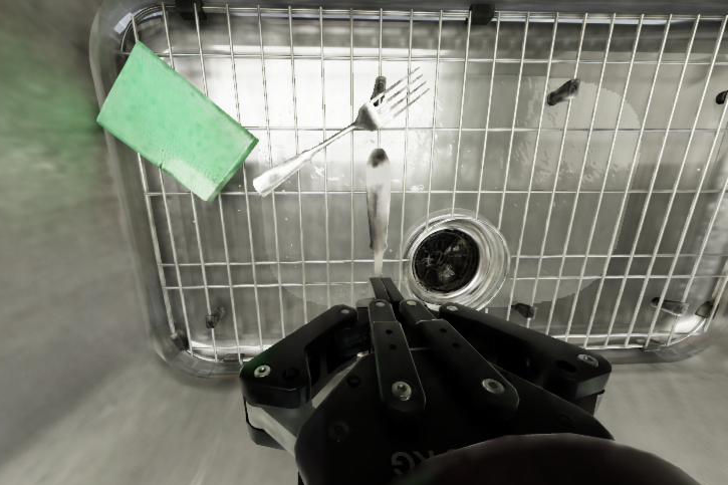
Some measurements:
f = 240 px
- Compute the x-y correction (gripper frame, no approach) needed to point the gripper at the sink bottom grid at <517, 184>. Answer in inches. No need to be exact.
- right: 7 inches, up: 3 inches
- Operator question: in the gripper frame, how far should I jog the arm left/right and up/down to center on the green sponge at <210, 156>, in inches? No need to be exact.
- left: 6 inches, up: 4 inches
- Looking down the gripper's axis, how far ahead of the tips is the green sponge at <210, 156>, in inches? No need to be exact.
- roughly 4 inches
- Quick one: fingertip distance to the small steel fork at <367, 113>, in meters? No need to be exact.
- roughly 0.17 meters
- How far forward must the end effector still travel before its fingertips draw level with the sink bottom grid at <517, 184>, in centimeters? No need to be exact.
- roughly 13 centimeters
